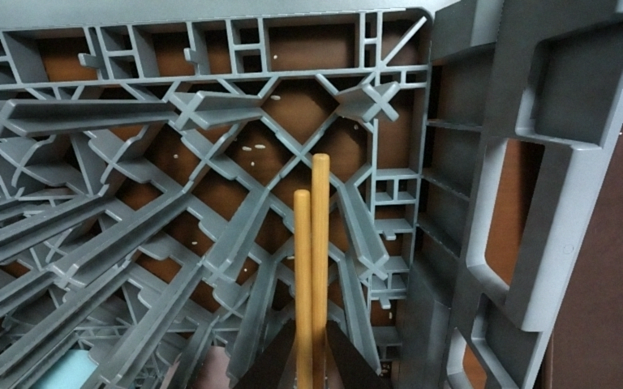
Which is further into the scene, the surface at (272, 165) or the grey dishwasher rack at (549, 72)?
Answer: surface at (272, 165)
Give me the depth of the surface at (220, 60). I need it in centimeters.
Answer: 15.3
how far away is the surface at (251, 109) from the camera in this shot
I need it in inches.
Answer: 5.4
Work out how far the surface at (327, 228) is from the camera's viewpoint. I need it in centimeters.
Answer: 9.6
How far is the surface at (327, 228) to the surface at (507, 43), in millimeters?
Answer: 91
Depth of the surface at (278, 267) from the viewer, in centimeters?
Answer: 18.7
